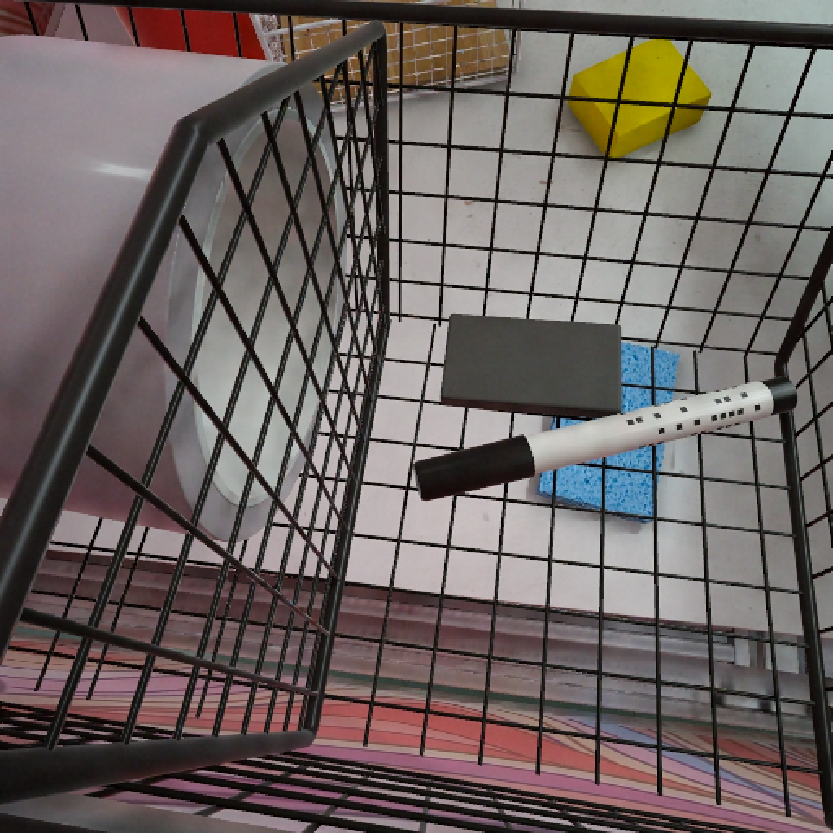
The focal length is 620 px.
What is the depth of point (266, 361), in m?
0.166
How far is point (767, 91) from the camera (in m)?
0.502
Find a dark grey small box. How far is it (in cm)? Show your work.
Position in the image: (573, 375)
Edges: (444, 360), (621, 372)
Apparent size = √((621 − 444)² + (372 − 360)²) = 177 px
Physical size ≈ 4.7 cm
Depth = focal length × physical size / apparent size = 620 × 4.7 / 177 = 16.5 cm
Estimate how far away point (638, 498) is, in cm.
39.7
